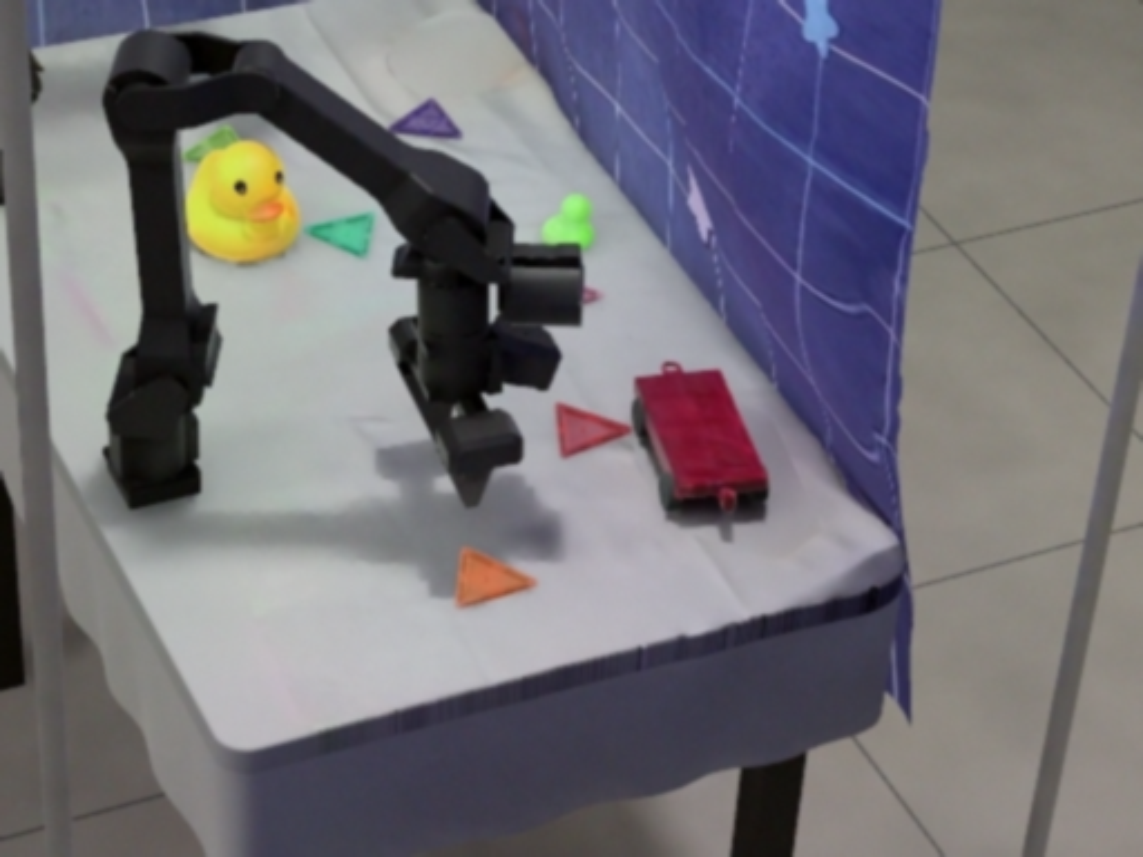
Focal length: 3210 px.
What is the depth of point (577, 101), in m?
3.091
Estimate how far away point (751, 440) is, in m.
2.667
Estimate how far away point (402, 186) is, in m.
2.430
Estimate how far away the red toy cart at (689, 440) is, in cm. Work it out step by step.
Real size: about 8.0 cm
Edge pixels: (656, 453), (743, 421)
Apparent size = sqrt((743 - 656)^2 + (453 - 421)^2) = 93 px
Depth = focal length * real size / apparent size = 3210 * 8.0 / 93 = 276.1 cm
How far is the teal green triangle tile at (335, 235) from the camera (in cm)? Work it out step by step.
Real size: about 5.9 cm
Edge pixels: (308, 235), (372, 235)
Apparent size = 372 - 308 = 64 px
Depth = focal length * real size / apparent size = 3210 * 5.9 / 64 = 295.9 cm
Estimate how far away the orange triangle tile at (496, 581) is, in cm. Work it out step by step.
Real size: about 6.4 cm
Edge pixels: (458, 577), (537, 586)
Apparent size = sqrt((537 - 458)^2 + (586 - 577)^2) = 80 px
Depth = focal length * real size / apparent size = 3210 * 6.4 / 80 = 256.8 cm
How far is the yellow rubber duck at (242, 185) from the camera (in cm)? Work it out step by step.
Real size: about 10.8 cm
Edge pixels: (242, 141), (242, 261)
Apparent size = 261 - 141 = 120 px
Depth = focal length * real size / apparent size = 3210 * 10.8 / 120 = 288.9 cm
